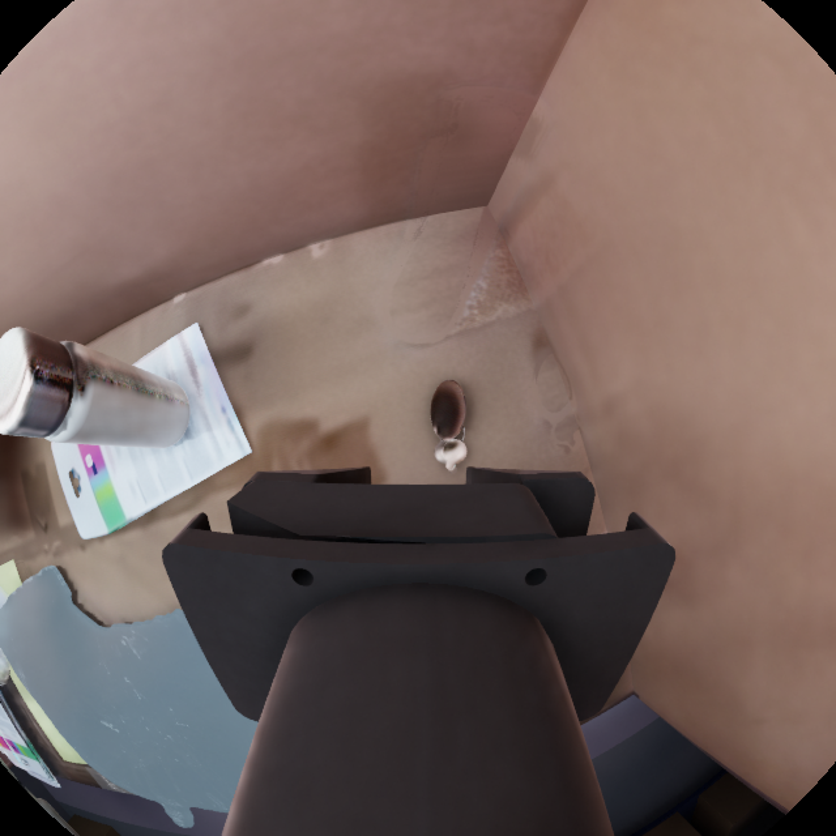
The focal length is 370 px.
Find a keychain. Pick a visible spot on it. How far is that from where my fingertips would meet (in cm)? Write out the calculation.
Where the fingertips would meet: at (418, 481), depth ≈ 16.4 cm
Keychain: at (447, 418), depth ≈ 31.0 cm
Forward = object depth - fingertip depth = 31.0 - 16.4 = 14.6 cm
Right of the fingertips ≈ 2.4 cm
Down from the fingertips ≈ -2.7 cm
Distance = sqrt(forward^2 + right^2 + down^2) = sqrt(14.6^2 + 2.4^2 + (-2.7)^2) = 15.0 cm
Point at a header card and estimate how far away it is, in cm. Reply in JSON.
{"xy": [128, 481], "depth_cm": 28.6}
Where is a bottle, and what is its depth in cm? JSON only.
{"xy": [161, 409], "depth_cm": 24.6}
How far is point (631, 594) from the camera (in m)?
0.06
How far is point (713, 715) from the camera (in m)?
0.18
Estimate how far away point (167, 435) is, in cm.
26.7
